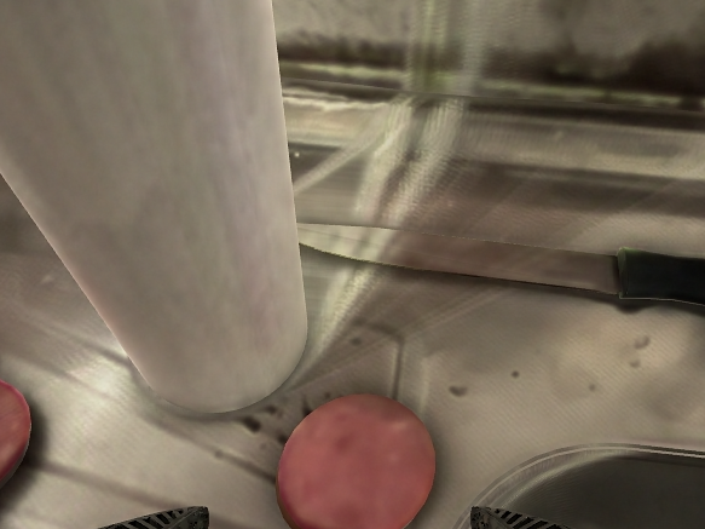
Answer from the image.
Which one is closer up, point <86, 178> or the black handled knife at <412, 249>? point <86, 178>
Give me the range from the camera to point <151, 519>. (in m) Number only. 0.141
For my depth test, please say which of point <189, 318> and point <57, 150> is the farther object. point <189, 318>
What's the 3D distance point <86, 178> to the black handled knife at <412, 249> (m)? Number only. 0.149
